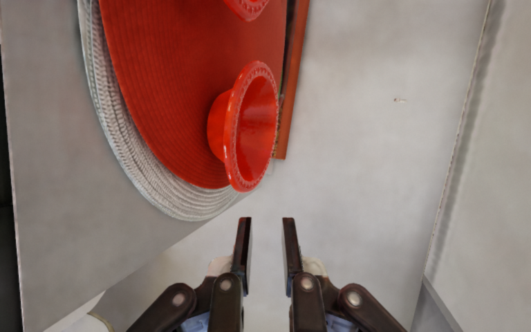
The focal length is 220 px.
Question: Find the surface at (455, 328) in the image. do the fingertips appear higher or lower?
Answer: Higher

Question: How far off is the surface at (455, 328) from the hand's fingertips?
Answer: 412 mm

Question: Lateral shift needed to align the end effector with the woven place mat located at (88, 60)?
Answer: Left 107 mm

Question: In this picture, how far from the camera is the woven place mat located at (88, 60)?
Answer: 133 mm

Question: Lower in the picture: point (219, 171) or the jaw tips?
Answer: The jaw tips

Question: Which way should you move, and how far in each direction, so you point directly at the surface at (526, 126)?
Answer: Right 328 mm, then up 8 mm

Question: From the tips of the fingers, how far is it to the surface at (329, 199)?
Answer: 419 mm

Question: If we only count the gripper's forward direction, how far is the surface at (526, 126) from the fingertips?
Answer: 165 mm

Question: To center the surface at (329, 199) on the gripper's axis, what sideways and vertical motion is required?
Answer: Right 152 mm, then down 228 mm

